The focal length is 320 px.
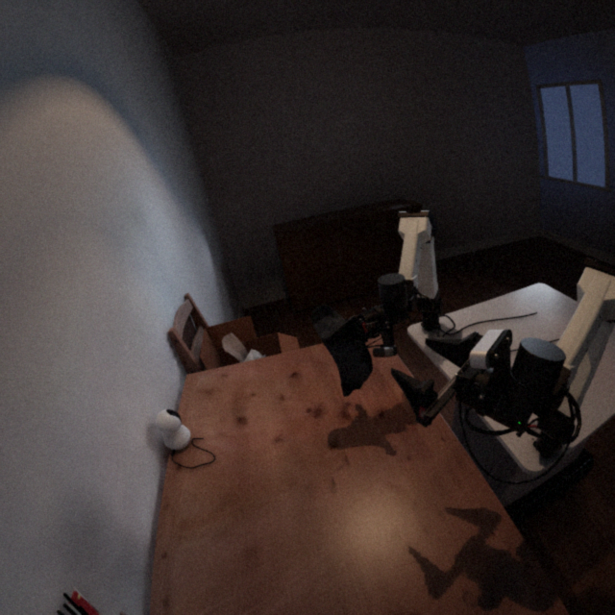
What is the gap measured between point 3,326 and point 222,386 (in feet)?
2.45

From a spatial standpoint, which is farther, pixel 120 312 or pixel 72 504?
pixel 120 312

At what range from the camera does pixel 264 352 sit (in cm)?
145.4

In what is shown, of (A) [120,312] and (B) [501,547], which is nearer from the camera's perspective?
(B) [501,547]

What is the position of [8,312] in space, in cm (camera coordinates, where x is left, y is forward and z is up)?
(49.2, 35.7, -0.9)

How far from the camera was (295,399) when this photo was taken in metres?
0.91

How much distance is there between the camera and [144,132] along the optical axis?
120.8 cm

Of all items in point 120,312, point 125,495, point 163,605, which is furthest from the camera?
point 120,312

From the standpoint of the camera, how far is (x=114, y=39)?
2.740 ft

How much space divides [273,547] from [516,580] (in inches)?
18.55

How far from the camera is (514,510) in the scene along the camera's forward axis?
2.842 feet

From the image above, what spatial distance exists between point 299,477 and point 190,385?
57.1 cm

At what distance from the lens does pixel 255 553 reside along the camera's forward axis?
0.50m

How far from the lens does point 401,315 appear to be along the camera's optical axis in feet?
2.26

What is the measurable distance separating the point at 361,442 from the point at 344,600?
0.38 meters

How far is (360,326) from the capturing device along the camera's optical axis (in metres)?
0.64

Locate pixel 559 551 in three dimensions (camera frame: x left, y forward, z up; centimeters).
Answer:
(-101.4, 71.0, -98.0)
